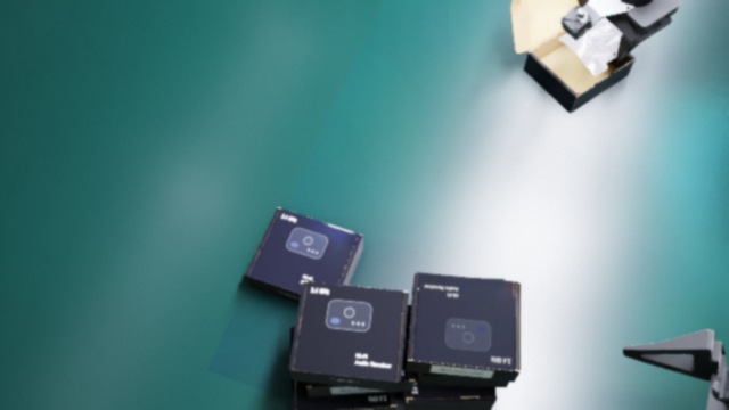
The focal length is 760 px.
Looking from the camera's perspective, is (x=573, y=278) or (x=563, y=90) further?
(x=563, y=90)

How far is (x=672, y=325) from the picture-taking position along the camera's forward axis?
85.3 cm

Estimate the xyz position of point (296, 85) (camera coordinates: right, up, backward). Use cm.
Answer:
(-9.1, 16.0, -101.9)

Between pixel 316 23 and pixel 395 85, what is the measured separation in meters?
0.157

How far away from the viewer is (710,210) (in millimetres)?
924

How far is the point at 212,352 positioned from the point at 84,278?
7.11 inches

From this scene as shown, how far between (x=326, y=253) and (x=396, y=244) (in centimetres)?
9.4

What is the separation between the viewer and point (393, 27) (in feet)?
3.507

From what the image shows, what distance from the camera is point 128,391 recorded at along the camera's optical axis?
818mm

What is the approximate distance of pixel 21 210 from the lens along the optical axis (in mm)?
928

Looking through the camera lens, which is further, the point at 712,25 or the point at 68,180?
the point at 712,25

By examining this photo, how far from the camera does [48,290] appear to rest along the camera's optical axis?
876 mm

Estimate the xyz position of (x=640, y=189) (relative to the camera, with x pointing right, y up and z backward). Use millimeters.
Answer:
(341, 19, -939)

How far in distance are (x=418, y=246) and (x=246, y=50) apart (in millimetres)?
377

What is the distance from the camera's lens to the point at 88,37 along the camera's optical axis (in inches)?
41.84

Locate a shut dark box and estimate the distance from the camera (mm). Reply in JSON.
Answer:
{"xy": [338, 320], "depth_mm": 743}

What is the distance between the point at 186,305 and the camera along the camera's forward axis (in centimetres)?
86.6

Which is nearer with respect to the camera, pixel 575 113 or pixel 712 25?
pixel 575 113
